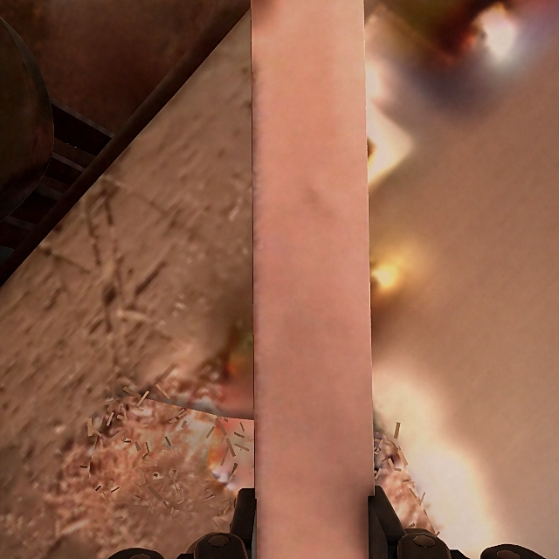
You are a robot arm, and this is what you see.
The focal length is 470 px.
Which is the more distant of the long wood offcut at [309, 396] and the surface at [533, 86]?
surface at [533, 86]

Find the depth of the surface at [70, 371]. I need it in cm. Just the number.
24.0

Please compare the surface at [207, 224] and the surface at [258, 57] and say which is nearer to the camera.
surface at [258, 57]

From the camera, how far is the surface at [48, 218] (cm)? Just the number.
29.0

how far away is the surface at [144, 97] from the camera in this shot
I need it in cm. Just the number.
92.3

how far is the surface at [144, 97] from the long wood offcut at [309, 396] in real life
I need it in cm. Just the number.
91.3

